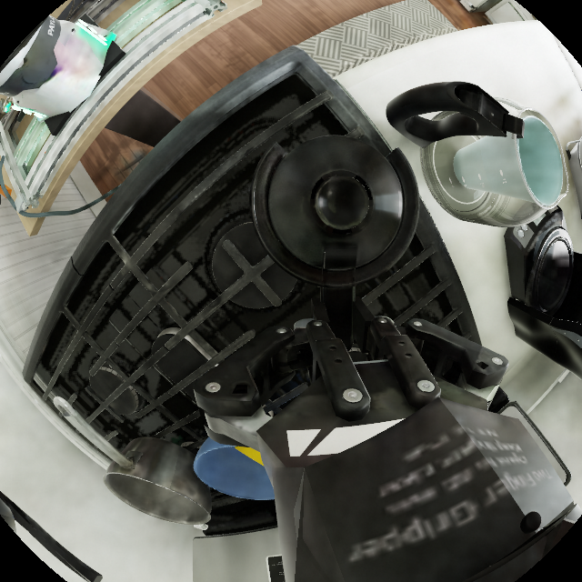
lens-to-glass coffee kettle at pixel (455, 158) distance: 18.2 cm
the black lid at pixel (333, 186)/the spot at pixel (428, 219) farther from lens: The spot at pixel (428, 219)
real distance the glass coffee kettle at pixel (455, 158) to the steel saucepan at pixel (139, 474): 53.5 cm
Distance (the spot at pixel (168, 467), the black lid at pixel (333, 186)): 40.4 cm
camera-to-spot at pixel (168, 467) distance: 27.7 cm
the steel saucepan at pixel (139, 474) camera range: 24.4 cm
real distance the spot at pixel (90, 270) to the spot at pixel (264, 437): 35.5 cm
